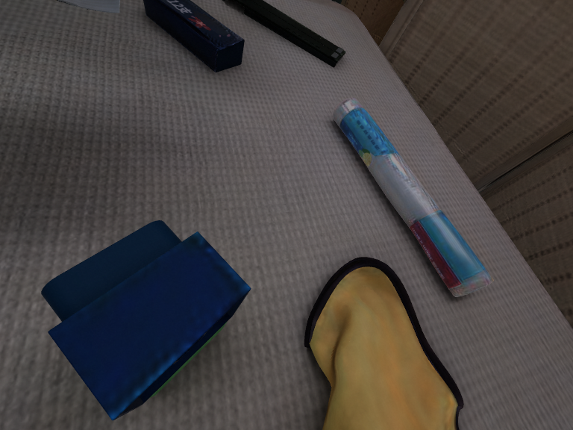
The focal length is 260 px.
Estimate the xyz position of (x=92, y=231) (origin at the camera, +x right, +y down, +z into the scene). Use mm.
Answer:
(-172, 15, 231)

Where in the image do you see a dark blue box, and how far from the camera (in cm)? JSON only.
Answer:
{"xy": [189, 33], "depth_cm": 38.7}

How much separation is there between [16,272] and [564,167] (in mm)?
922

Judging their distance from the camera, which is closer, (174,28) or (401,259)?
(401,259)

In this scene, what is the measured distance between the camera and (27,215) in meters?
0.220

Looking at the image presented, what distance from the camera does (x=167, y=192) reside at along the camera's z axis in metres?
0.273

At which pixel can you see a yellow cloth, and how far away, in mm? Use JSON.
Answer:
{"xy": [369, 361], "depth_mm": 206}

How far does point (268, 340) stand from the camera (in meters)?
0.230

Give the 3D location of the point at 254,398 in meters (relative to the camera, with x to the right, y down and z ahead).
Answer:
(-0.026, 0.144, 0.205)

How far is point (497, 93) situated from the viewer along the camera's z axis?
63.6 centimetres

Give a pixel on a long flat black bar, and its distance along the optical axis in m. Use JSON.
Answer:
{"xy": [277, 17], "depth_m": 0.533}

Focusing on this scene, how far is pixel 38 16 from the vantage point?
345mm

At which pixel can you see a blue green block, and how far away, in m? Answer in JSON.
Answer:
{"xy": [121, 352], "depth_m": 0.093}

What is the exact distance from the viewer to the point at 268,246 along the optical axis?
10.90 inches

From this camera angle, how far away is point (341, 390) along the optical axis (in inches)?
7.23

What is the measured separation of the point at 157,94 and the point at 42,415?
0.333m

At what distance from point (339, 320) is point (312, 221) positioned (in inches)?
4.53

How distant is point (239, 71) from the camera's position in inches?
16.69

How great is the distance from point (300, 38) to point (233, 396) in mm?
590

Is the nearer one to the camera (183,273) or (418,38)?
(183,273)

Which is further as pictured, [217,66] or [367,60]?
[367,60]
